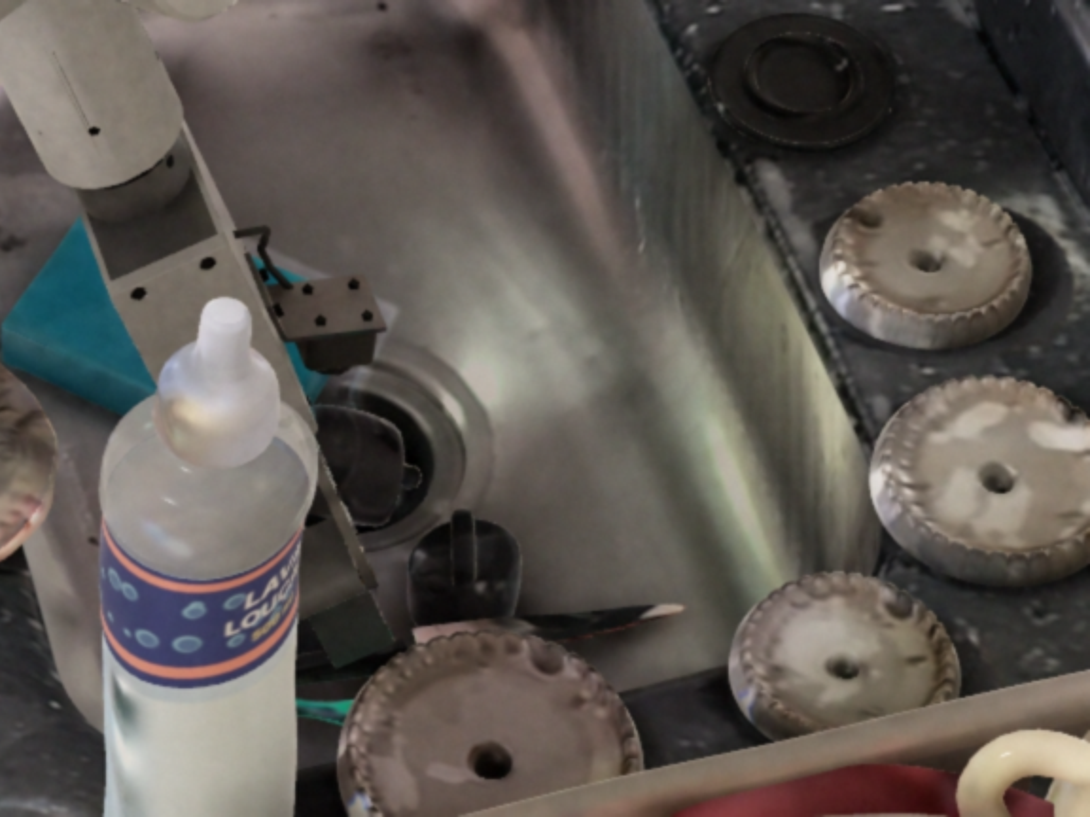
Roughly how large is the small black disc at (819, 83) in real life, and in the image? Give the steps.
True size ~ 6.7 cm
Opposite edges: (710, 83), (895, 83)
Size in pixels = 895 - 710 = 185 px
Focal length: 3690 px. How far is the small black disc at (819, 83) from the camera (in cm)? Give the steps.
Distance from the camera = focal length * true size / size in pixels = 3690 * 6.7 / 185 = 133.6 cm
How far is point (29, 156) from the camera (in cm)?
148.7
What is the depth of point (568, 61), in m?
1.46
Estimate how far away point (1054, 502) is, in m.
1.21
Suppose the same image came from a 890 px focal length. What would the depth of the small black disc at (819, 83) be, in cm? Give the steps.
Distance from the camera = focal length * true size / size in pixels = 890 * 6.7 / 185 = 32.2 cm
